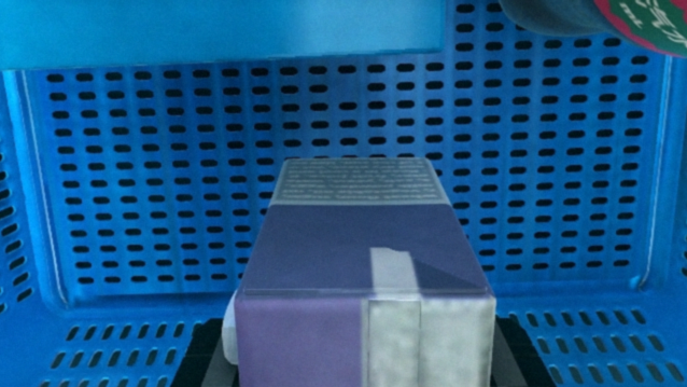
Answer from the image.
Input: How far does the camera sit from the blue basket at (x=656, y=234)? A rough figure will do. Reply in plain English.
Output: Looks like 29 centimetres.
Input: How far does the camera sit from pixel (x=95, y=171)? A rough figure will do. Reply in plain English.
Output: Looks like 28 centimetres.
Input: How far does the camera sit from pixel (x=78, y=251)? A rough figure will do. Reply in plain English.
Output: Looks like 29 centimetres.
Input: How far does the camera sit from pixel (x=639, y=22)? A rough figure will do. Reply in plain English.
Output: Looks like 14 centimetres.
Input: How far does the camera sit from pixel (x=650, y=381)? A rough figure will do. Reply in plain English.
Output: Looks like 25 centimetres.
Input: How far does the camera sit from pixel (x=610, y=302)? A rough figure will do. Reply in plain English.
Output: Looks like 29 centimetres.
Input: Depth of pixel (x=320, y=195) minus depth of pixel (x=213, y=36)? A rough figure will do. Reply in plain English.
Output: Looks like 4 centimetres.
